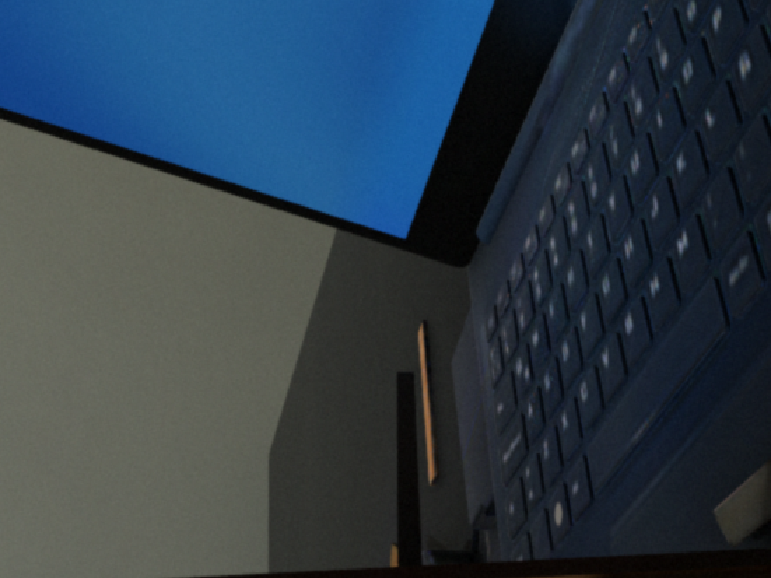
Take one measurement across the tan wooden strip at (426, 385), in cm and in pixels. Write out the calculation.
Real size ~ 9.1 cm
Edges: (422, 323), (434, 485)
Size in pixels = sqrt((434 - 422)**2 + (485 - 323)**2) = 162 px
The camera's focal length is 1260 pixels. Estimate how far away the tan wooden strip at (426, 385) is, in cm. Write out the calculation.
Distance from the camera = focal length * real size / size in pixels = 1260 * 9.1 / 162 = 70.8 cm
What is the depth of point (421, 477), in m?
0.680
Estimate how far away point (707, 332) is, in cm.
28.8
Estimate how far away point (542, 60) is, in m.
0.409
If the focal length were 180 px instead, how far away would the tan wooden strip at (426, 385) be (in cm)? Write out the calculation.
Distance from the camera = focal length * real size / size in pixels = 180 * 9.1 / 162 = 10.1 cm
